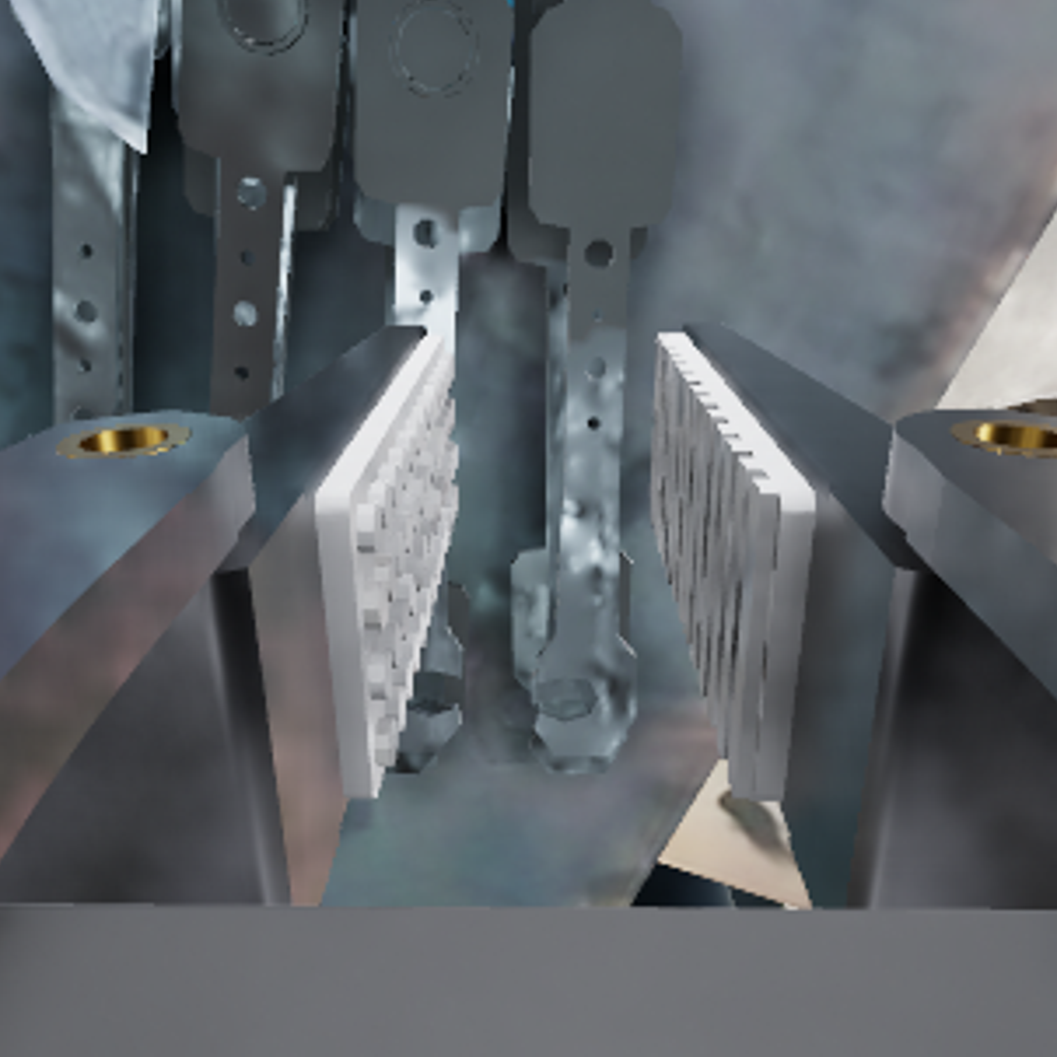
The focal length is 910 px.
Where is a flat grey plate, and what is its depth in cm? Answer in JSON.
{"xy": [558, 257], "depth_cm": 18.5}
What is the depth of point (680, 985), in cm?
2.0
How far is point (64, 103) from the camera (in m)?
0.168
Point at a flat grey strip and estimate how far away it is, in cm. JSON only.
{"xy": [236, 61], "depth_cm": 16.4}
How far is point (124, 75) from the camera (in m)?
0.157
